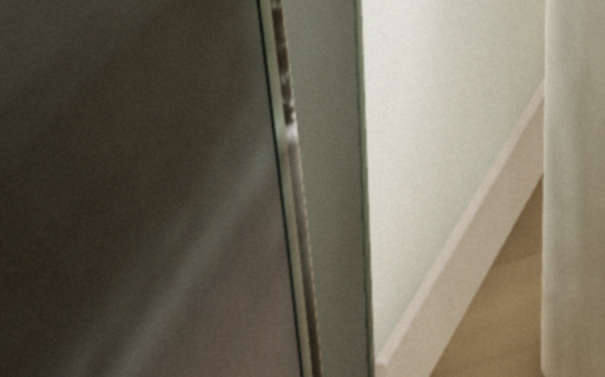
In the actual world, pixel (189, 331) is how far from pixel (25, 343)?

0.06 m

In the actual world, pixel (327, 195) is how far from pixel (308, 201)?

0.03 m

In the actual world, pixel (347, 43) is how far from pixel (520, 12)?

0.35 m

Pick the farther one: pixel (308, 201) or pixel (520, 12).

pixel (520, 12)

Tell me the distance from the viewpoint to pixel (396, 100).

1.30 m

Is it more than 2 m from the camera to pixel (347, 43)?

no

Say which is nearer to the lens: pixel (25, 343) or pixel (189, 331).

pixel (25, 343)

